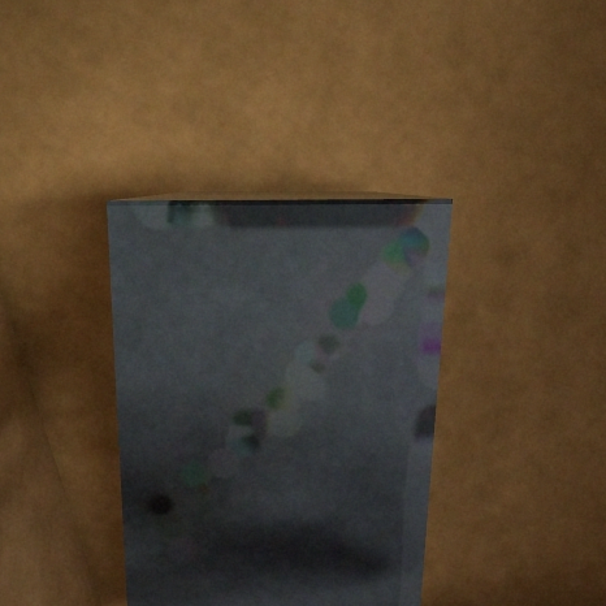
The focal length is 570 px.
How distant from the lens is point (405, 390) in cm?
12.4

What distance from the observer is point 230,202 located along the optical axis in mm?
115

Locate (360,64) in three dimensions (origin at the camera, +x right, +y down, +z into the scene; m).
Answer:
(0.020, -0.085, 0.208)

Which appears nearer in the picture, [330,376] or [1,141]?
[330,376]

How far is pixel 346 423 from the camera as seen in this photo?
0.126 meters

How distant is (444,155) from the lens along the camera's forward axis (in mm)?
216

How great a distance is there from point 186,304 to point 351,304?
1.37 inches

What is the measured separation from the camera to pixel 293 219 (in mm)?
115

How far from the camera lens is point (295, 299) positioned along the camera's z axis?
11.9 cm

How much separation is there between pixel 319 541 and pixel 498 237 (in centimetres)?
14.0

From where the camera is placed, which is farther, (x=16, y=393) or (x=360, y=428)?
(x=16, y=393)

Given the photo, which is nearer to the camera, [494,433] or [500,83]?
[500,83]

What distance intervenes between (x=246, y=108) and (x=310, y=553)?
5.97 inches

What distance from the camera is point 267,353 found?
12.2cm

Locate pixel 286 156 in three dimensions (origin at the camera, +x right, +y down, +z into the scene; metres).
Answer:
(-0.006, -0.054, 0.212)

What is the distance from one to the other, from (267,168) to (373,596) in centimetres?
14.6

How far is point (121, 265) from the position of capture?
0.382 feet
